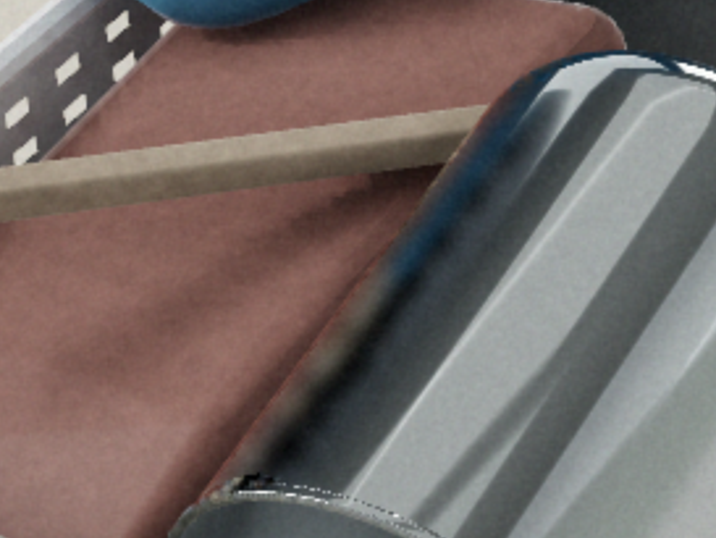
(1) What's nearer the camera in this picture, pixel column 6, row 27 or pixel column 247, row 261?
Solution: pixel column 247, row 261
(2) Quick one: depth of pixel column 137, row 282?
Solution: around 47.9 cm
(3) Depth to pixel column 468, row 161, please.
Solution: around 44.5 cm
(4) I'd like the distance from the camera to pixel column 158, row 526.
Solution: around 45.1 cm
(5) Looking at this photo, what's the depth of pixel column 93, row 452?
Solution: around 46.0 cm
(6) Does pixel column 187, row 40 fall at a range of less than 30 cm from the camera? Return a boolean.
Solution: false
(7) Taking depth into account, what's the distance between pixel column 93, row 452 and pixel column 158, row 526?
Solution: around 1.5 cm
